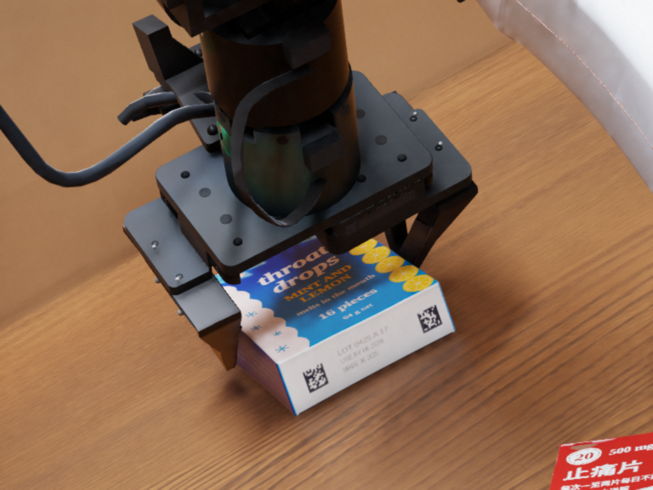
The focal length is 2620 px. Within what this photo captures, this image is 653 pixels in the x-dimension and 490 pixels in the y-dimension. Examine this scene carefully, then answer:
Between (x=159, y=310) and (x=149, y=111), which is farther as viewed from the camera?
(x=159, y=310)

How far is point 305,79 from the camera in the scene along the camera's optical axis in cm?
101.6

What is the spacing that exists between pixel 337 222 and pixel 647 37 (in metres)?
0.42

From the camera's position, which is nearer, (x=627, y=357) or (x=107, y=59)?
(x=627, y=357)

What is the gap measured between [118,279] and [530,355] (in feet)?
0.93

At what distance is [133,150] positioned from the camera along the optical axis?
1013mm

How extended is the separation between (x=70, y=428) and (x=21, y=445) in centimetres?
2.3

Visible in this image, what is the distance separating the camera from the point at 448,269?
1201 mm

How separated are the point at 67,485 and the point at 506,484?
21.7 centimetres

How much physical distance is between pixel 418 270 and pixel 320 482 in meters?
0.12

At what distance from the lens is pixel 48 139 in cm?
129.9

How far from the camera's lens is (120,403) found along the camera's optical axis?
1.19m

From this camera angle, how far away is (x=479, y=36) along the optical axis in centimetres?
141.5

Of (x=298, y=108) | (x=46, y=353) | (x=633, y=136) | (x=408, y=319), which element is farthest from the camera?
(x=46, y=353)

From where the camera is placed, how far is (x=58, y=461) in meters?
1.16

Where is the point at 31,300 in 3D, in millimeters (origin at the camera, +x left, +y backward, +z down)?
(147, -1310, 28)

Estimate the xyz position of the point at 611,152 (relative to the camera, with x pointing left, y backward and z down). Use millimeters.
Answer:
(-137, -1256, -44)

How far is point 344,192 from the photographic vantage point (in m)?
1.08

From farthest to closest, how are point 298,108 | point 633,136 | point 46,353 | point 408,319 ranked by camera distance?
point 46,353
point 408,319
point 298,108
point 633,136

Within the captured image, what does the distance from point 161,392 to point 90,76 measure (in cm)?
19.7

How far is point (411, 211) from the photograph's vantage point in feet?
3.62

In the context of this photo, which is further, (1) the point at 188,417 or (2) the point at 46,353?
(2) the point at 46,353

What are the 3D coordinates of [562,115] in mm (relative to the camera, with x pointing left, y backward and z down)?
(-119, -1315, -65)
